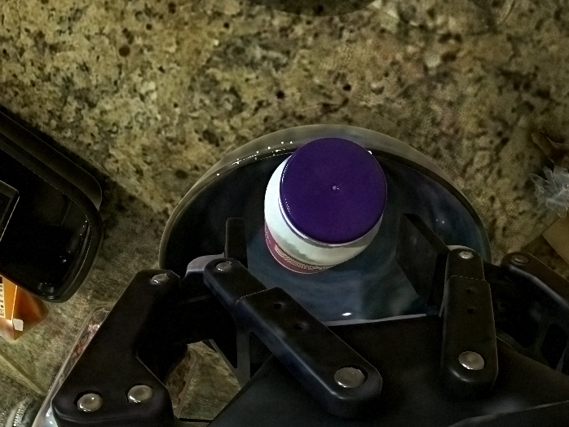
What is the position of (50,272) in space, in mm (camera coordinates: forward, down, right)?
(322, 53, -201)

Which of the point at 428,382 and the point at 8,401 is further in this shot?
the point at 8,401

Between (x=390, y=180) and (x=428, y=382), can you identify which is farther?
(x=390, y=180)

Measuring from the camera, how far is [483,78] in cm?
20.4

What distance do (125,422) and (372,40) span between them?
0.198 meters

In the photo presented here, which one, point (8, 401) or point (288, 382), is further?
point (8, 401)

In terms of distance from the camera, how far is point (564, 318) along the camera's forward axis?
9.9 centimetres

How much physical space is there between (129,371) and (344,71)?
18.4 centimetres

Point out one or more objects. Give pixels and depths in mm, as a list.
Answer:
- purple-capped bottle (338, 215): 148 mm

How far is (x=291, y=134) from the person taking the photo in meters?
0.185

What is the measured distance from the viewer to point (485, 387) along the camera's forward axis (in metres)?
0.071

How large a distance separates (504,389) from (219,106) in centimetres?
20.5

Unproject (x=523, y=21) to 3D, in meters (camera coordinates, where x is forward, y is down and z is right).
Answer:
(0.180, -0.097, 0.127)

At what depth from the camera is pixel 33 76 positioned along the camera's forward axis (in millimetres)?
230

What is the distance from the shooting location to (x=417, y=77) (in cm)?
21.0

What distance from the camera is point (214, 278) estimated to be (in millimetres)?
113

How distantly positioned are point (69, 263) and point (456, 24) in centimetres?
33.4

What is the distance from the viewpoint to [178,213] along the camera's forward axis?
20.1cm
